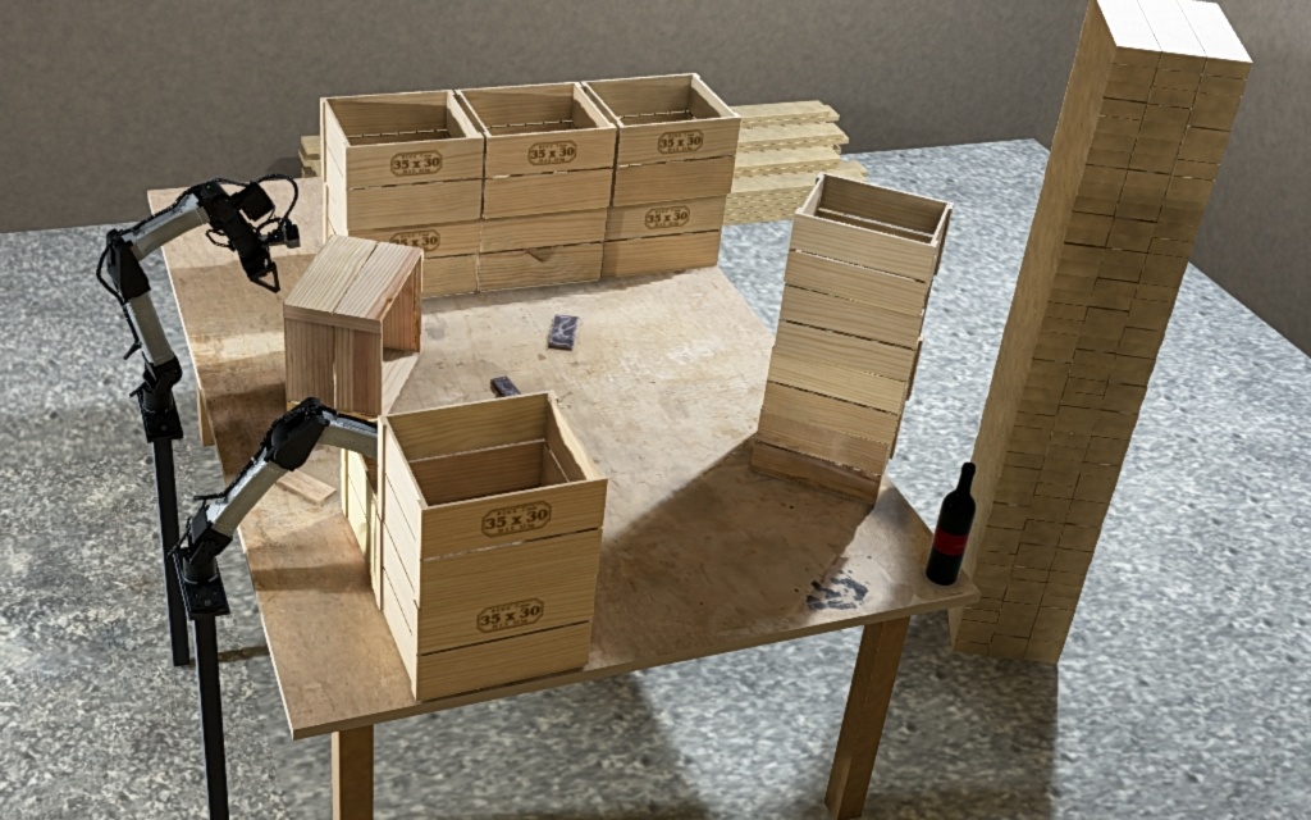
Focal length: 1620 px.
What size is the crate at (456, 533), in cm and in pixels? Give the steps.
Physical size ~ 37.9 cm
Edges: (478, 401), (507, 592)
Apparent size = sqrt((507 - 478)**2 + (592 - 401)**2) = 193 px
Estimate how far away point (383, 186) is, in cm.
406.9
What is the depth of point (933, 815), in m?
4.033
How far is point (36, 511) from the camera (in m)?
4.684
